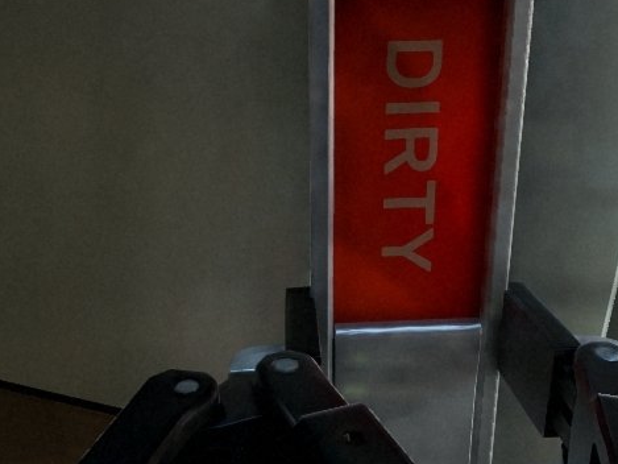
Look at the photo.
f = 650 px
Comparing the surface at 519,195 with the surface at 219,421, the object at greater depth is the surface at 519,195.
Of the surface at 353,237 and the surface at 608,259, the camera is farther from the surface at 608,259.
distance from the surface at 608,259 to the surface at 219,421 is roughly 15cm
Between the surface at 110,372 and the surface at 434,236, the one closer to the camera is the surface at 434,236.
The depth of the surface at 410,241 is 16cm.
